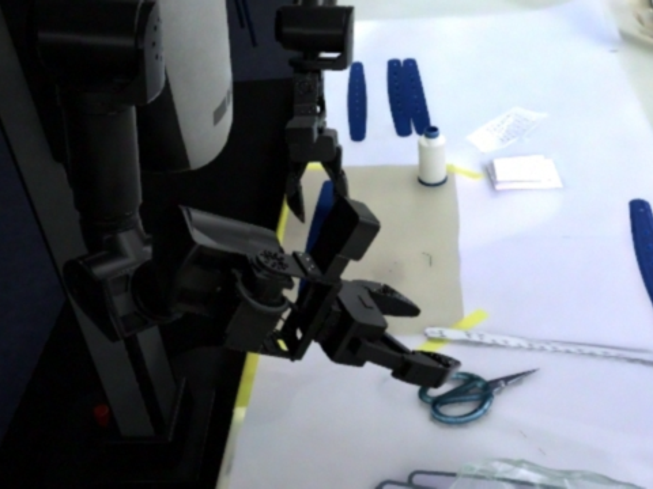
<question>Which is nearest the camera out of the blue strap at (395, 65) and the white ruler at (553, 344)? Tell me briefly.</question>
<answer>The white ruler.</answer>
<question>So is the white thread spool at (436, 155) further from the camera than 1m, would you say?</question>
<answer>yes</answer>
<question>Please tell me the depth of the scissors at (452, 398) as seen from the camera. Give it in metres. Answer in a sentence.</question>
<answer>It's about 1.12m away.</answer>
<question>Depth check: is pixel (569, 222) in front of pixel (216, 203) from the camera's point of view?</question>
<answer>yes</answer>
<question>How far away from the viewer does pixel (410, 114) sit? Give it in metres. Tell me briefly.</question>
<answer>Looks like 1.80m.</answer>
<question>In this picture, how far from the camera is pixel (328, 476)? Give it in metres. Tell me briefly.</question>
<answer>Close to 1.05m.</answer>
